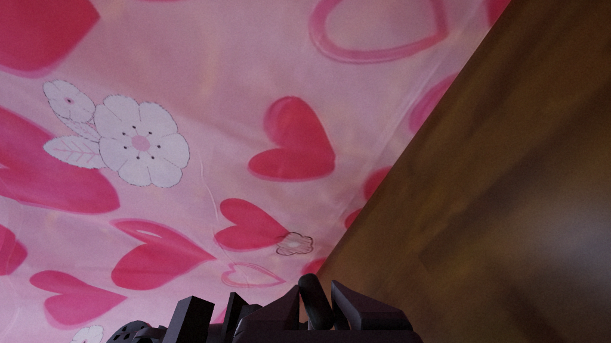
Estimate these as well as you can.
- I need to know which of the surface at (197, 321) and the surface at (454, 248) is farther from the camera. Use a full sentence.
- Comparing the surface at (454, 248) and the surface at (197, 321), the more distant object is the surface at (454, 248).
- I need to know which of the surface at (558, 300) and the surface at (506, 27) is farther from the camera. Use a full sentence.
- Comparing the surface at (506, 27) and the surface at (558, 300), the more distant object is the surface at (506, 27).
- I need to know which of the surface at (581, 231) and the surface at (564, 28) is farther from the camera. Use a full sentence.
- Comparing the surface at (564, 28) and the surface at (581, 231), the more distant object is the surface at (564, 28).
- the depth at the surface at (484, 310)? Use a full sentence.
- The image puts the surface at (484, 310) at a depth of 207 mm.
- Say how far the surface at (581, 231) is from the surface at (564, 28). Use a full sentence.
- Going straight from the surface at (581, 231) to the surface at (564, 28) covers 173 mm.
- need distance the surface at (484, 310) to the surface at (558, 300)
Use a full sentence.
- The straight-line distance between the surface at (484, 310) and the surface at (558, 300) is 57 mm.
